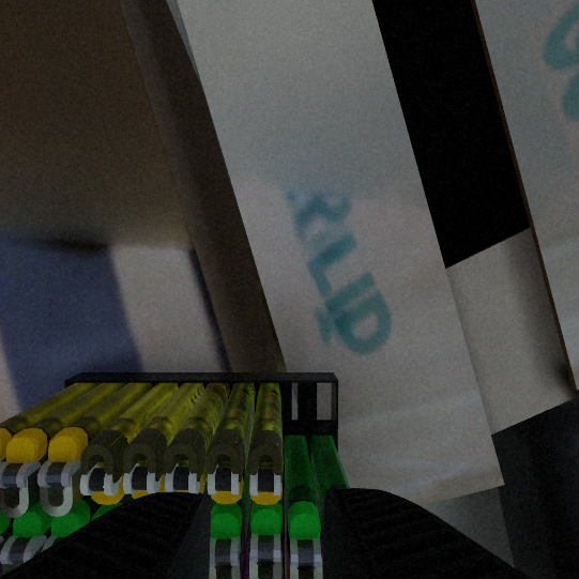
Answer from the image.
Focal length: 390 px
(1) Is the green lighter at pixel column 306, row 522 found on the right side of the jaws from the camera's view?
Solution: yes
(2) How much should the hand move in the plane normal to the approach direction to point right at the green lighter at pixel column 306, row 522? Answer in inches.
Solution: right: 0.4 in; down: 0.7 in
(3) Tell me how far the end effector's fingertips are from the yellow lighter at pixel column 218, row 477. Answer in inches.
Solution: approx. 1.4 in
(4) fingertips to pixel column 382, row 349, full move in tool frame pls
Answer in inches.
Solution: right: 2.4 in; up: 1.0 in; forward: 5.1 in
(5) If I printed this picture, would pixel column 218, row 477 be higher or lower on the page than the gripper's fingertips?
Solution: higher
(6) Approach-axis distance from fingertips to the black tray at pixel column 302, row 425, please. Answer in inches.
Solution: approx. 4.1 in
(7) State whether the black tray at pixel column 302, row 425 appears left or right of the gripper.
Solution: right
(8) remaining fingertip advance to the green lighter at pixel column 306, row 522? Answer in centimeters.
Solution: approx. 3.7 cm
